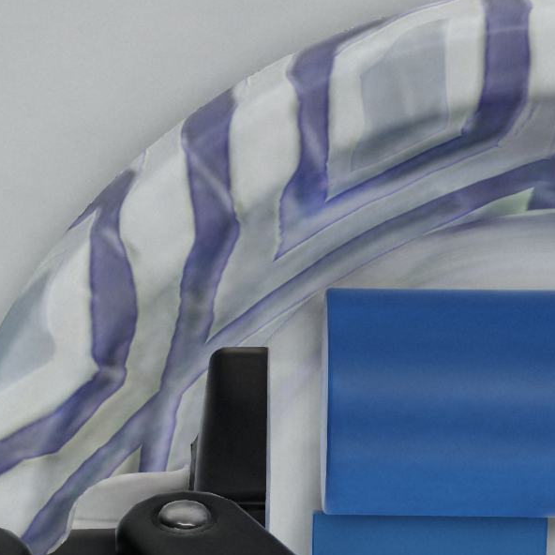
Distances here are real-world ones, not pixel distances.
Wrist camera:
Point (501, 184) lies at a distance from point (344, 529) of about 5 centimeters.
The distance between the lens and point (501, 184) is 17 centimeters.
From the look of it, point (544, 190) is 18 centimeters from the camera.
Seen from the camera, point (284, 36) lies at a depth of 19 centimeters.
The segment joining point (245, 112) and point (284, 36) has a length of 4 centimeters.
The nearer to the camera, of point (181, 499) and point (245, 112), is point (181, 499).
A string stretched from point (181, 499) to point (487, 197) would measure 7 centimeters.
The distance from the camera to point (344, 529) is 17 centimeters.
